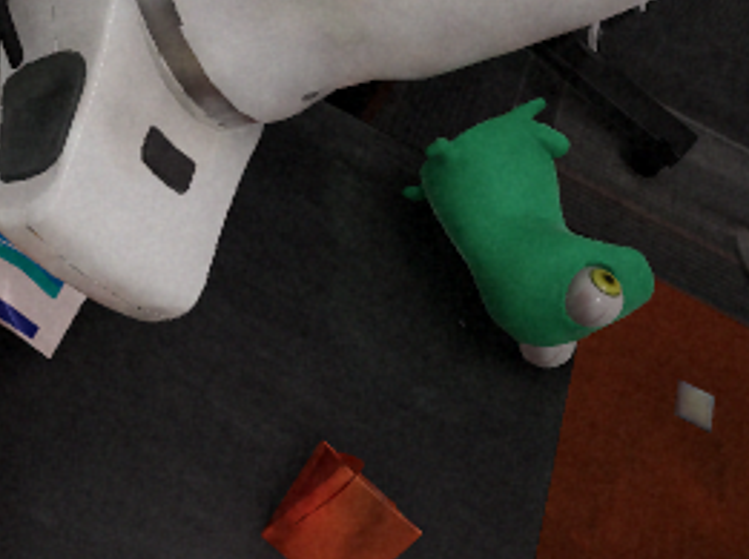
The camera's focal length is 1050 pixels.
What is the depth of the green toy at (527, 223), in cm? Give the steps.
Real size ≈ 11.4 cm
Edge pixels: (462, 132), (602, 328)
Apparent size = sqrt((602 - 462)^2 + (328 - 132)^2) = 241 px
Distance from the camera = focal length * real size / apparent size = 1050 * 11.4 / 241 = 49.7 cm
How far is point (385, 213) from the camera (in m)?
0.546
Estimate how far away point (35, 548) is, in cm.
40.1
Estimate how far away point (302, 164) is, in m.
0.549
